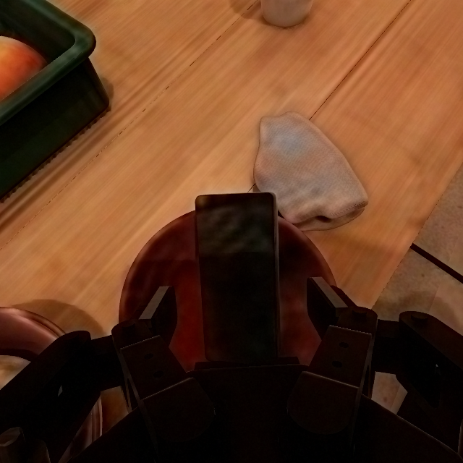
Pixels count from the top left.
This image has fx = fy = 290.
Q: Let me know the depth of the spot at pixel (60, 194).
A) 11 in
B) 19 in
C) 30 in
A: A
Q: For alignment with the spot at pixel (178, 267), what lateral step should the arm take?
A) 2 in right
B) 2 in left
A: B
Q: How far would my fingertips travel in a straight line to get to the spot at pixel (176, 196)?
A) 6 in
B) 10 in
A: A
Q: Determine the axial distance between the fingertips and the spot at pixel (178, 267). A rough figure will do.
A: 3 in
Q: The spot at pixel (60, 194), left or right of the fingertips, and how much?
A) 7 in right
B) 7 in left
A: B
